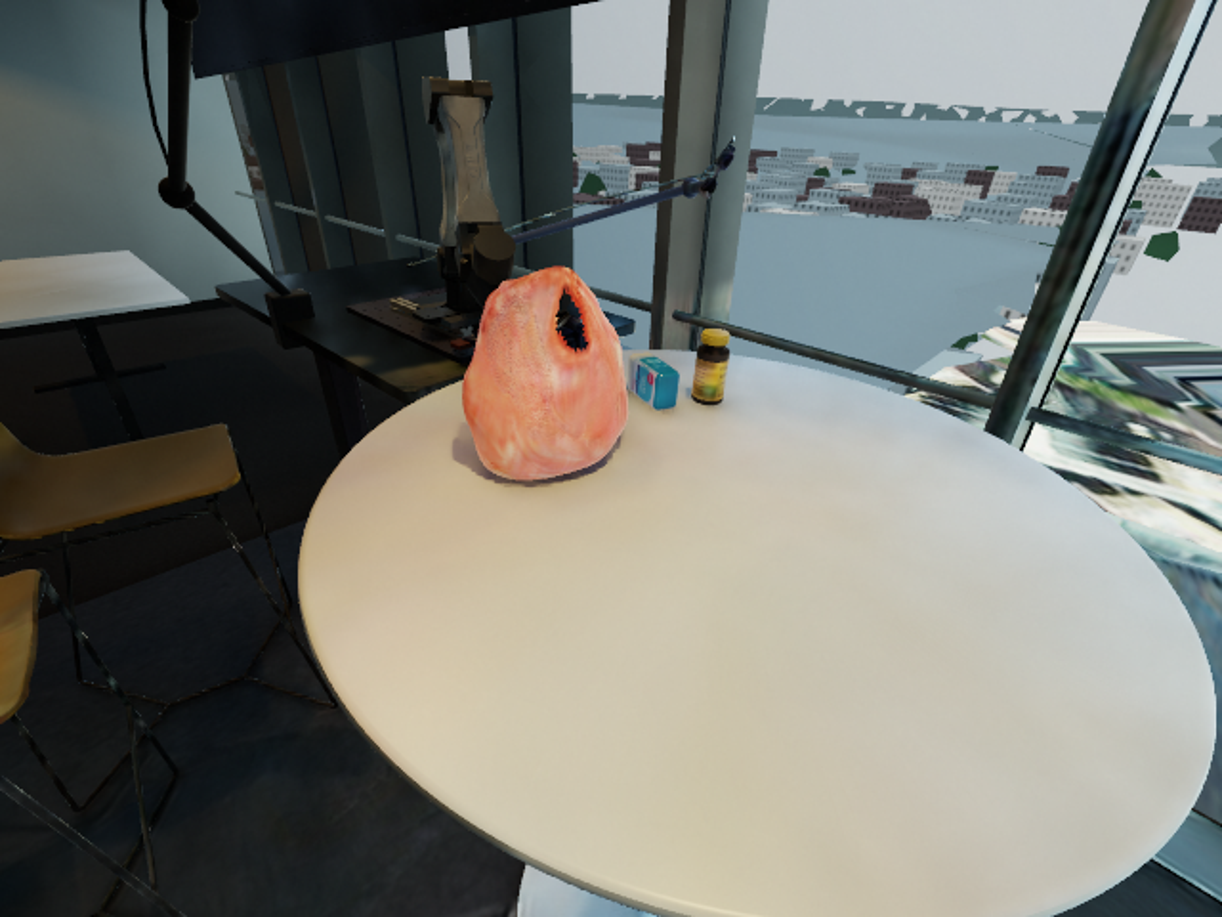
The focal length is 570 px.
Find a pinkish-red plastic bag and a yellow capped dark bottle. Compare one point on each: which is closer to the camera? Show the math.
Pinkish-red plastic bag: pixel (524, 425), depth ≈ 61.3 cm
Yellow capped dark bottle: pixel (703, 388), depth ≈ 84.6 cm
Comparison: 61.3 < 84.6
Answer: pinkish-red plastic bag
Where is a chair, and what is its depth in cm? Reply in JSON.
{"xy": [96, 480], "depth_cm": 128.5}
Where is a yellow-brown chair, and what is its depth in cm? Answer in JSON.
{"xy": [20, 589], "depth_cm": 96.4}
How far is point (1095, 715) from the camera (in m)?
0.418
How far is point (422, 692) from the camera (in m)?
0.409
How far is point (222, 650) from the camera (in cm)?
176.4
